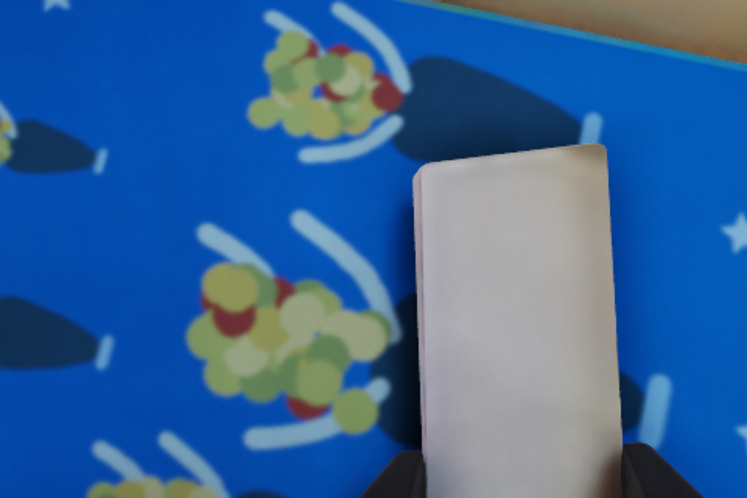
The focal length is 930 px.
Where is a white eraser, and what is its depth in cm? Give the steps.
Location: (528, 234)
Edge pixels: (422, 413), (620, 405)
Apparent span = sqrt((620 - 422)**2 + (413 - 405)**2) = 198 px
Actual span ~ 2.5 cm
Depth = focal length * actual span / apparent span = 930 * 2.5 / 198 = 11.7 cm
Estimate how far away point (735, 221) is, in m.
0.14
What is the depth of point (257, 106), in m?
0.14
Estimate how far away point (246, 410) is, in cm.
13.4
